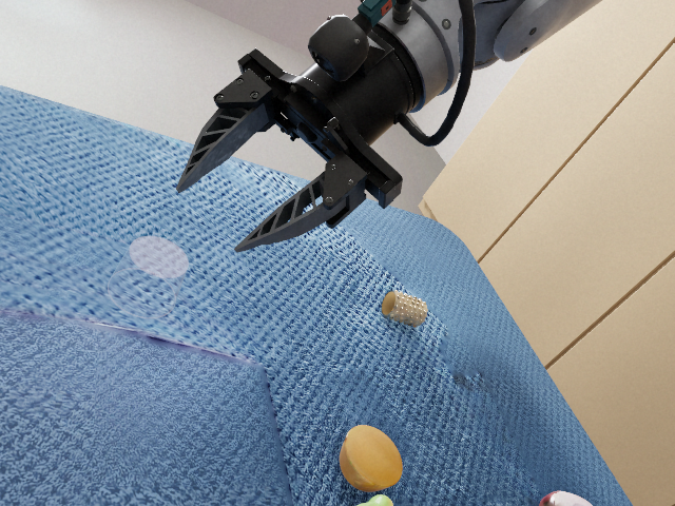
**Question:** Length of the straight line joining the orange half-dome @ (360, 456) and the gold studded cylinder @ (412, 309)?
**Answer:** About 16.8 cm.

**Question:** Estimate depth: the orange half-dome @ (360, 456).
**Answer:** About 32.1 cm.

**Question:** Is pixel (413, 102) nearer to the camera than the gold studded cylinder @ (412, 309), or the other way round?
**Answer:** Pixel (413, 102).

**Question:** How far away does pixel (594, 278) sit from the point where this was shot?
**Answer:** About 181.2 cm.

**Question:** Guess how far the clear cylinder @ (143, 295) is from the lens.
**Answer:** About 32.8 cm.

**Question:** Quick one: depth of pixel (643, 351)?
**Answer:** About 163.0 cm.

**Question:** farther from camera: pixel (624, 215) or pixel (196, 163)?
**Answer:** Pixel (624, 215).

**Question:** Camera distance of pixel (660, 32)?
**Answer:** About 179.9 cm.

